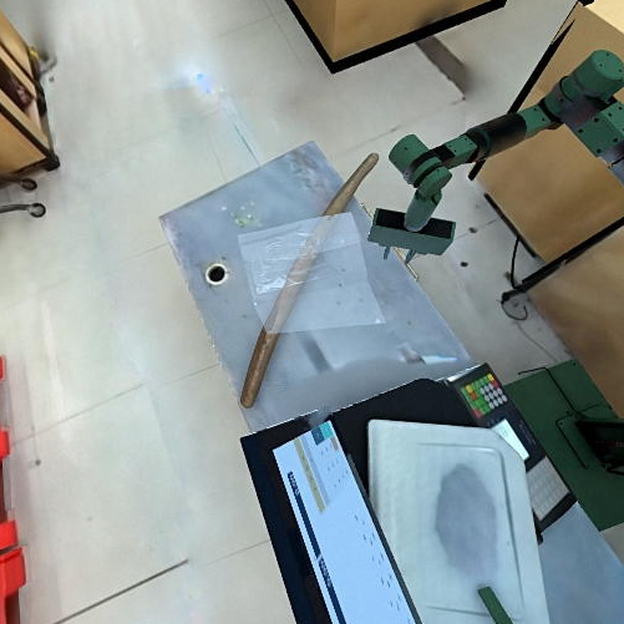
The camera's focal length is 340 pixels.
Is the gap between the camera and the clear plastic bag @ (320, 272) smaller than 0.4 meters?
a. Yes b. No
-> b
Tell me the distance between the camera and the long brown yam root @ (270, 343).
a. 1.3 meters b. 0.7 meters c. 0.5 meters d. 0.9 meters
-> d
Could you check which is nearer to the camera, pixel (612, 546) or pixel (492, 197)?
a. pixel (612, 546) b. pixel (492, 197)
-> a
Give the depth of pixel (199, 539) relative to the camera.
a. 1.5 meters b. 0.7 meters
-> a
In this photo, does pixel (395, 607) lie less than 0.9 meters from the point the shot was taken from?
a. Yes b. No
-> a
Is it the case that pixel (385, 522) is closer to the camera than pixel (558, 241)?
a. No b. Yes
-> b
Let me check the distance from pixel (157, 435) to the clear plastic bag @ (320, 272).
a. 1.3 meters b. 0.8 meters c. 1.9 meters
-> a
